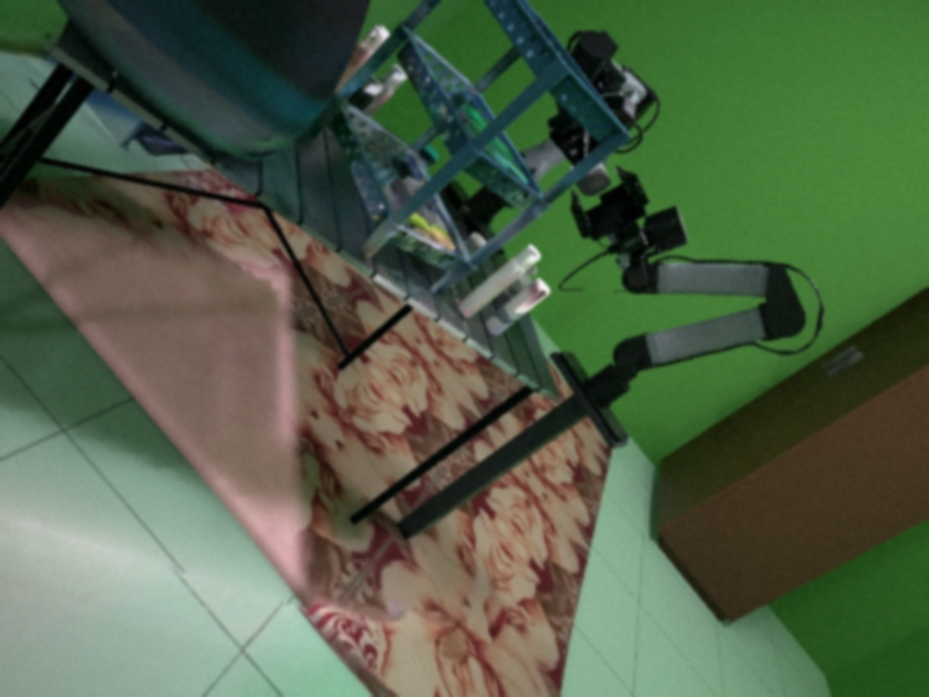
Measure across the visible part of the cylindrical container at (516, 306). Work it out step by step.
True size ~ 12.2 cm
Edges: (488, 329), (545, 283)
Apparent size = sqrt((545 - 488)**2 + (329 - 283)**2) = 73 px
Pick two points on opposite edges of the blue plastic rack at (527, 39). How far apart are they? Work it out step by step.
True size ~ 33.8 cm
Edges: (376, 49), (525, 228)
Apparent size = sqrt((525 - 376)**2 + (228 - 49)**2) = 233 px
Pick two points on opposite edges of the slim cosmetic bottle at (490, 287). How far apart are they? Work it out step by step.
True size ~ 12.5 cm
Edges: (460, 313), (520, 263)
Apparent size = sqrt((520 - 460)**2 + (313 - 263)**2) = 78 px
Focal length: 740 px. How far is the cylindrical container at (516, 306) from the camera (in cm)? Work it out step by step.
Depth = focal length * true size / apparent size = 740 * 12.2 / 73 = 123.7 cm
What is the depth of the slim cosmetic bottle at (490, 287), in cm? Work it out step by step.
Depth = focal length * true size / apparent size = 740 * 12.5 / 78 = 118.6 cm
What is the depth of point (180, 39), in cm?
77.8
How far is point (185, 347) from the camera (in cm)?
140.7
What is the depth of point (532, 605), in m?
1.79
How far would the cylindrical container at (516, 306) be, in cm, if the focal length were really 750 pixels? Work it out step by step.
Depth = focal length * true size / apparent size = 750 * 12.2 / 73 = 125.3 cm
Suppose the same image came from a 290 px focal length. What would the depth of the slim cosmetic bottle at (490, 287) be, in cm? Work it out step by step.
Depth = focal length * true size / apparent size = 290 * 12.5 / 78 = 46.5 cm
